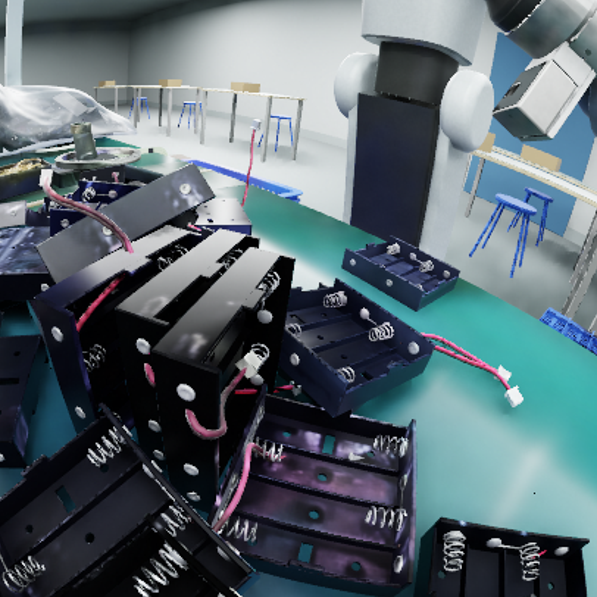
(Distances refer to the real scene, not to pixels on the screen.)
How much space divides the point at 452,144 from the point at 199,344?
623mm

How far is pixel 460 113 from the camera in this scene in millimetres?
510

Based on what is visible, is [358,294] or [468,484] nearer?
[468,484]

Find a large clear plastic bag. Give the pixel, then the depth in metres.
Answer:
(22, 127), 0.445 metres

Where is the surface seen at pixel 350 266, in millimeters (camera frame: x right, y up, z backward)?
(35, 21, -258)

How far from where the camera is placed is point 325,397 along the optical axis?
12.6 cm

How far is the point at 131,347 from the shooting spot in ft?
0.29

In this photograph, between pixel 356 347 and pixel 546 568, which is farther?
pixel 356 347

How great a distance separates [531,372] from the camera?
195 millimetres

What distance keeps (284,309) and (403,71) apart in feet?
1.94

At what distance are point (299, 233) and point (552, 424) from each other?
229 mm

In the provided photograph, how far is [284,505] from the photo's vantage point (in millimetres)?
111

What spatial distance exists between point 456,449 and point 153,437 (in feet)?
0.38

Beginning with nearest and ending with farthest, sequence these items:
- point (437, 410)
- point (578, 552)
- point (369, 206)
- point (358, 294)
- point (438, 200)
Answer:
point (578, 552), point (437, 410), point (358, 294), point (438, 200), point (369, 206)

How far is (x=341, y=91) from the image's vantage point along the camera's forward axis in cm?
63.5

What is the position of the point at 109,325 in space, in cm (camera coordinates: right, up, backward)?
(-6.1, -0.8, -11.4)

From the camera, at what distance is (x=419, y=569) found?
9.4 cm

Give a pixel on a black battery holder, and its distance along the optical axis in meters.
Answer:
[409,352], 0.164 meters

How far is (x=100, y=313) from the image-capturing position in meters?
0.11
